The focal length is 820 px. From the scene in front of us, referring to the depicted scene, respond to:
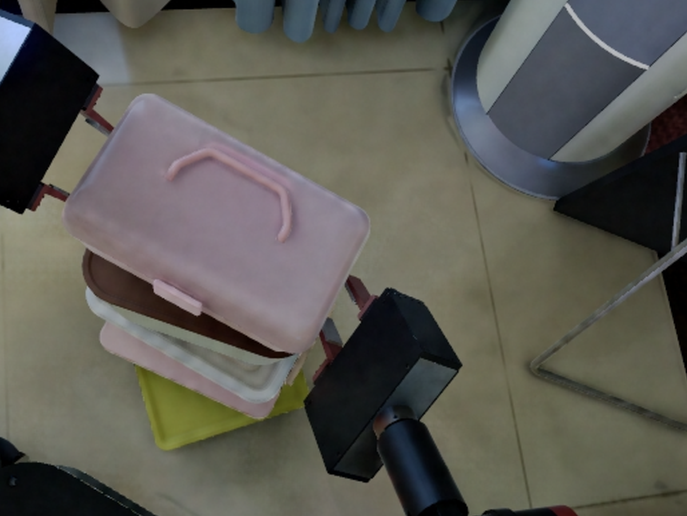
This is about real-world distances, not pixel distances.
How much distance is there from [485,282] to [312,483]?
449 millimetres

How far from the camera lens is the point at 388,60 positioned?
1499mm

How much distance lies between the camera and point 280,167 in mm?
746

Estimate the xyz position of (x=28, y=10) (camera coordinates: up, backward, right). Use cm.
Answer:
(36.6, -119.8, -46.5)

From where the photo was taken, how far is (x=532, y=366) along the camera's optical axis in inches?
53.47

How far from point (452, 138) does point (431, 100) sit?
81 mm

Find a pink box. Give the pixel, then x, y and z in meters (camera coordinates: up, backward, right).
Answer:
(225, 207), at (0.044, -0.719, -0.105)

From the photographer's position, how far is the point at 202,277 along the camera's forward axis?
704 mm

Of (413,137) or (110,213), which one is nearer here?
(110,213)

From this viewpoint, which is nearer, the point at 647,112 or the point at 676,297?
the point at 647,112

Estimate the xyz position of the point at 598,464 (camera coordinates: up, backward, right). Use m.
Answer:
(-0.342, -1.357, 0.422)

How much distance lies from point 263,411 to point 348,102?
1.980 ft

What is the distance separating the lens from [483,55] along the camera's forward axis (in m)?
1.437

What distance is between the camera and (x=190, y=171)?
72.1 centimetres

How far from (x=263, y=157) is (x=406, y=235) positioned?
0.692m

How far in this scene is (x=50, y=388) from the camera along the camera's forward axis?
125.0 cm

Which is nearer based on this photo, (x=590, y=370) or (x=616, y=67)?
(x=616, y=67)

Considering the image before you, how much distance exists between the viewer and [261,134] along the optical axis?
1420 millimetres
